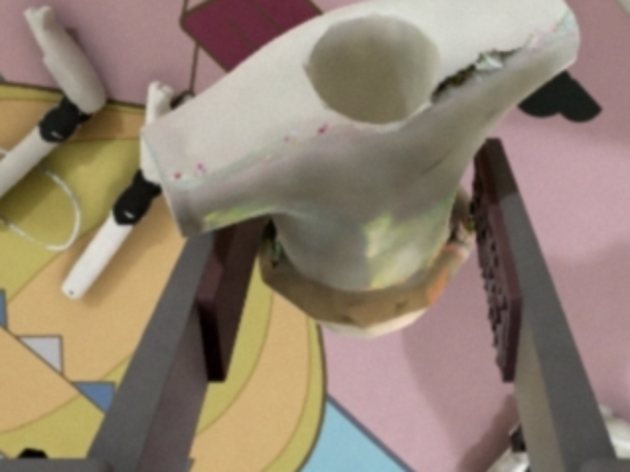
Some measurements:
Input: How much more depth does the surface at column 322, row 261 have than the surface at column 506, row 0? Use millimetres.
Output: 32 millimetres.
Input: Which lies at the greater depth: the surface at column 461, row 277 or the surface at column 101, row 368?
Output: The surface at column 101, row 368.
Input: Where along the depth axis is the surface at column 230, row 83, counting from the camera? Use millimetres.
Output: 125 millimetres.
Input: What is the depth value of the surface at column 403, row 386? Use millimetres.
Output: 289 millimetres.
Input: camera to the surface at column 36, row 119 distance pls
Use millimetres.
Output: 264 millimetres.
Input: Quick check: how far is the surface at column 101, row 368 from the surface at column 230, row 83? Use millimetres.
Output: 214 millimetres.
